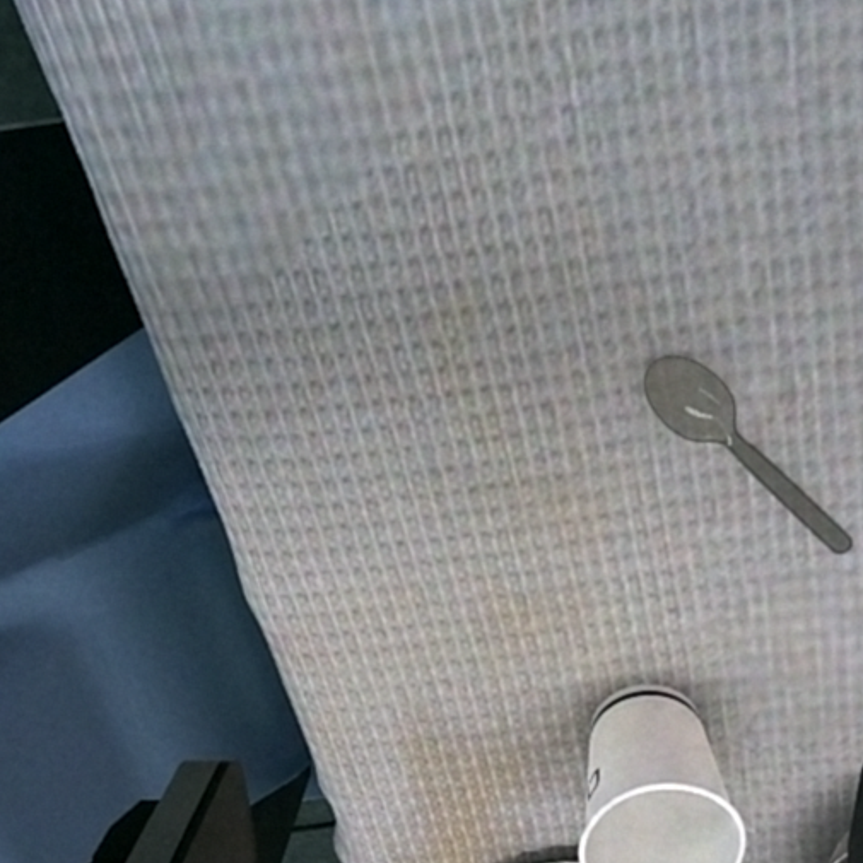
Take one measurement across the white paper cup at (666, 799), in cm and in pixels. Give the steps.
Actual size ≈ 6.7 cm
Opposite edges: (588, 792), (733, 806)
Size in pixels = sqrt((733 - 588)^2 + (806 - 792)^2) = 146 px
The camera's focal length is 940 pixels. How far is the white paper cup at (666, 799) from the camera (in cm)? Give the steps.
Distance = focal length * actual size / size in pixels = 940 * 6.7 / 146 = 43.1 cm
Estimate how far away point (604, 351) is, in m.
0.397
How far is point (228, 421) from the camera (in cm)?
41.0
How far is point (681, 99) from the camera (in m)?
0.352
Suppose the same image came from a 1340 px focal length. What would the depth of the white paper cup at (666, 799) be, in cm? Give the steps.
Distance = focal length * actual size / size in pixels = 1340 * 6.7 / 146 = 61.5 cm
